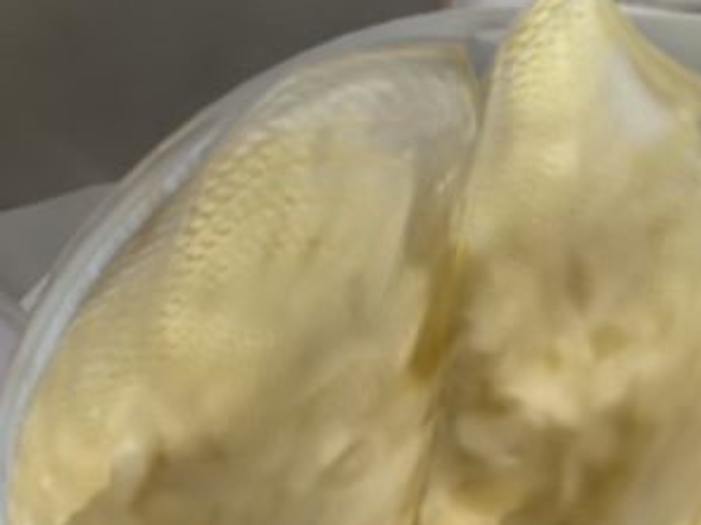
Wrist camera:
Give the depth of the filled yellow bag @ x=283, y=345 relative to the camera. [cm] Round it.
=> 12
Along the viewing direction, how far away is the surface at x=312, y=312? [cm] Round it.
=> 12
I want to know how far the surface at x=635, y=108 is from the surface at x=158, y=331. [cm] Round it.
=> 7
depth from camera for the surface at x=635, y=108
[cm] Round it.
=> 14
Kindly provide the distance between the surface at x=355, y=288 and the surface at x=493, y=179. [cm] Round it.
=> 3
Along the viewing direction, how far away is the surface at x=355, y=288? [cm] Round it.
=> 12
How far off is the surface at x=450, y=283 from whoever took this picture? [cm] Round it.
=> 14
